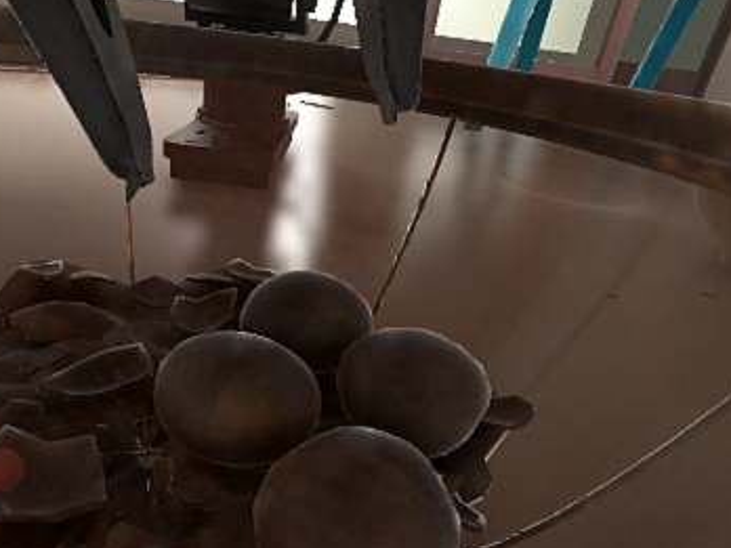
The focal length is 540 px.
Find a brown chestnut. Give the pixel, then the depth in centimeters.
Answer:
[385,366], 9.3 centimeters

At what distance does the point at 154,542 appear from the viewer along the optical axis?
0.221 feet

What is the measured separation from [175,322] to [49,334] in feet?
0.088

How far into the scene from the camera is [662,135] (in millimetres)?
109

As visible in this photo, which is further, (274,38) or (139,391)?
(274,38)

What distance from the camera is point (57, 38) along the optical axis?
0.068 metres

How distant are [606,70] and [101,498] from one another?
1.711 m

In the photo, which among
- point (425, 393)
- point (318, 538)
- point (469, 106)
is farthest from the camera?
point (469, 106)

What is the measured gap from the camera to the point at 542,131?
0.405 ft

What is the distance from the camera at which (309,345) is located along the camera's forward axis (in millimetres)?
105

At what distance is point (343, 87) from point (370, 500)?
112 mm

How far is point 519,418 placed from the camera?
0.099 metres

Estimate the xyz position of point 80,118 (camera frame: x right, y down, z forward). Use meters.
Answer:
(-0.040, -0.022, 0.074)

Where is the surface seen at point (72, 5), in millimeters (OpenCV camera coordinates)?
(-37, -34, 67)

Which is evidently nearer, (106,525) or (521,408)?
(106,525)

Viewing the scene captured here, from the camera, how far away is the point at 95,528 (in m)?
0.070

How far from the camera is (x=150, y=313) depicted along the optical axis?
0.420ft

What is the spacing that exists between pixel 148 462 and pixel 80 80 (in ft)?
0.193
